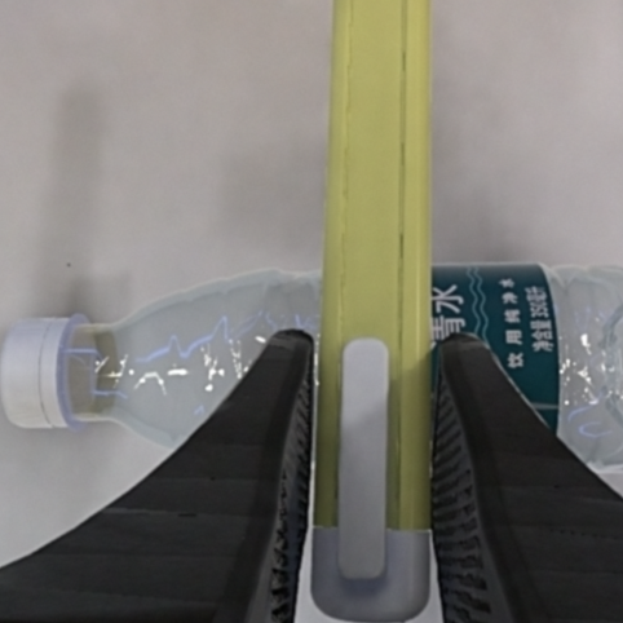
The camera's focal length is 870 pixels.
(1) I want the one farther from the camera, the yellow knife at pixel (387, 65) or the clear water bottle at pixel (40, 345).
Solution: the clear water bottle
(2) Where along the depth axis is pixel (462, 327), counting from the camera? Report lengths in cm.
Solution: approx. 22.0 cm
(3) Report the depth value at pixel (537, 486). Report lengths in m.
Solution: approx. 0.079 m
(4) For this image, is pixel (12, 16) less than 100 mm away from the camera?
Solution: no
